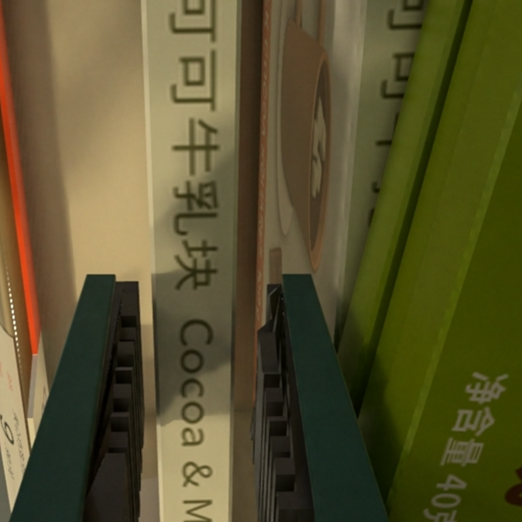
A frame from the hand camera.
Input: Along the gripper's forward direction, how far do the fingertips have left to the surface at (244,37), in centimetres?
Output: 8.1 cm.
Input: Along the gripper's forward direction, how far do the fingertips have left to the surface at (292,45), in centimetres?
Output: 4.4 cm.
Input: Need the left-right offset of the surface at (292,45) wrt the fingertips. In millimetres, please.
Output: Right by 16 mm.
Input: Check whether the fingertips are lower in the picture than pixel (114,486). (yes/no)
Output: No.
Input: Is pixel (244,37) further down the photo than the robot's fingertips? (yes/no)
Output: No.
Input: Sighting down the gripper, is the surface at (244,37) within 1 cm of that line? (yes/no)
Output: No.
